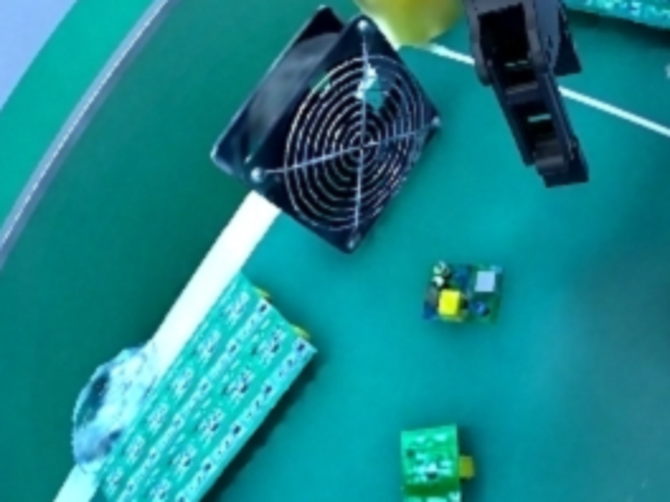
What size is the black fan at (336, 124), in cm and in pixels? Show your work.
Real size ≈ 12.0 cm
Opposite edges: (277, 207), (393, 46)
Apparent size = sqrt((393 - 277)^2 + (207 - 46)^2) = 198 px
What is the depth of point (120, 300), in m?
0.522
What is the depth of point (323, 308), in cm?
38.4
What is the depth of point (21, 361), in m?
0.585
